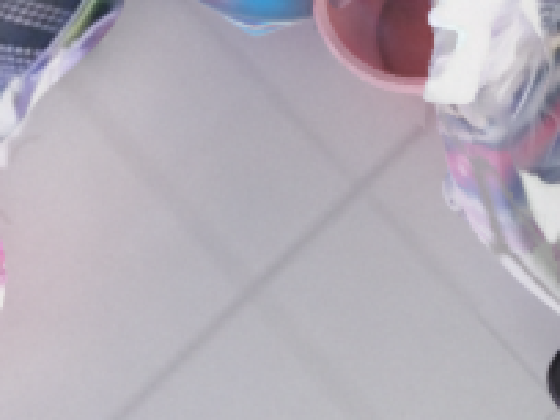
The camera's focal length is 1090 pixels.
(1) What depth would a depth sensor at the camera report for point (39, 9)? Give it in feet.
Solution: About 7.7 feet.
(2) what is distance between point (536, 204) and point (39, 9)
Give it in feet.
Solution: About 4.2 feet.
(3) Need depth of point (479, 42) from the camera. Give it in feet.
Solution: About 4.3 feet.
